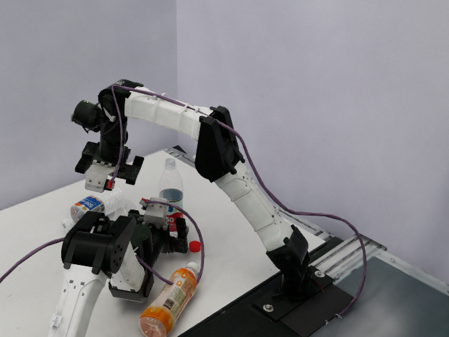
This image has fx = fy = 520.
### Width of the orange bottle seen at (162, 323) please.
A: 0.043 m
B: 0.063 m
B

